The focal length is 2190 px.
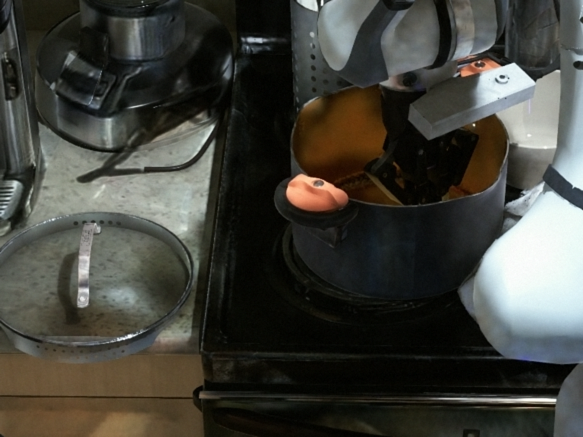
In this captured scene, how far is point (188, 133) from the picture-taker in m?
2.588

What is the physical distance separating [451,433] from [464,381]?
6.7 cm

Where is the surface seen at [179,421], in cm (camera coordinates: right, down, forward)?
(-12.4, 22.4, 242.4)

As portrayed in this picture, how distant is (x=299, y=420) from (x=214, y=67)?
0.534 m

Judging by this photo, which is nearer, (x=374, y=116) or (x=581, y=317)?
(x=581, y=317)

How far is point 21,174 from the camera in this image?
2499mm

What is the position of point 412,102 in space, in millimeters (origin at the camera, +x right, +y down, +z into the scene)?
(121, -116, 2201)

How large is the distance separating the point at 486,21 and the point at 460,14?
0.029 m

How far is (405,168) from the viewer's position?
2.254 m

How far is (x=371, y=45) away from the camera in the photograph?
6.631ft

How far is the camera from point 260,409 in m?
2.234

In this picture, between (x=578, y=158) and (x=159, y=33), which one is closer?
(x=578, y=158)

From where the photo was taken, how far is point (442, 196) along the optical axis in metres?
2.286

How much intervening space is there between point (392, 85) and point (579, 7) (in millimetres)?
565

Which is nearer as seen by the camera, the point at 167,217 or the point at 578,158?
the point at 578,158

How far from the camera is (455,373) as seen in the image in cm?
219.8

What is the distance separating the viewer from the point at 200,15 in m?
2.662
